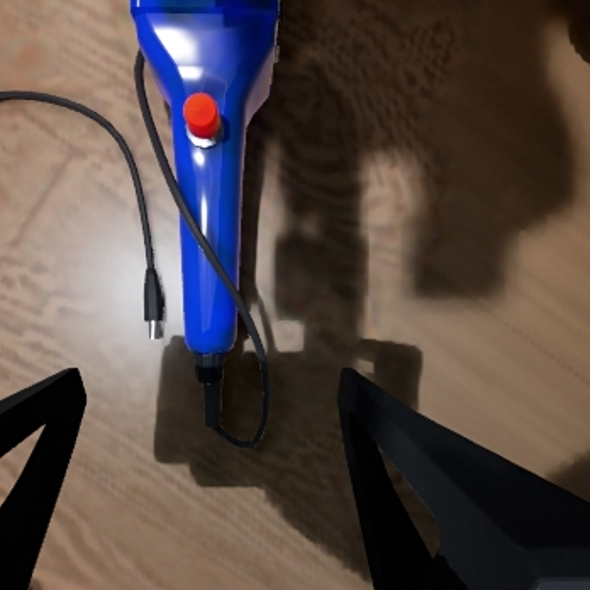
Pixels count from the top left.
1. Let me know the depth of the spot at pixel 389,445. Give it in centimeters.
About 8.3 centimeters
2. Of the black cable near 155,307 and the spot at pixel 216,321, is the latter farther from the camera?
No
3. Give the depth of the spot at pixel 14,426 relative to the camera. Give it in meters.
About 0.076 meters
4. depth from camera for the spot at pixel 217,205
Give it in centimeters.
About 14.4 centimeters
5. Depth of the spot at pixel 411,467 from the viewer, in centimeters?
About 7.4 centimeters
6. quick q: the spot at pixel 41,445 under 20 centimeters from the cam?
Yes
